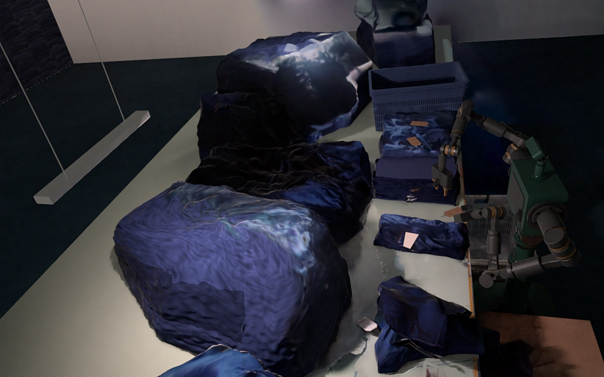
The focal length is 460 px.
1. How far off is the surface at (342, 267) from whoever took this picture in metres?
2.27
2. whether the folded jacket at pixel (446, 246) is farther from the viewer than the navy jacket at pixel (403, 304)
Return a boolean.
True
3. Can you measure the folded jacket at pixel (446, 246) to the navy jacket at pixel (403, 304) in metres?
0.62
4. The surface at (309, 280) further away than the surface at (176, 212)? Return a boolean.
False
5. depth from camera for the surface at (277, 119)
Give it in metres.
3.42
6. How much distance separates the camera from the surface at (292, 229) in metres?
2.14
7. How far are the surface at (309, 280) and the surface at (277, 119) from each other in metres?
1.73
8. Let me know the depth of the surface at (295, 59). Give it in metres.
3.71
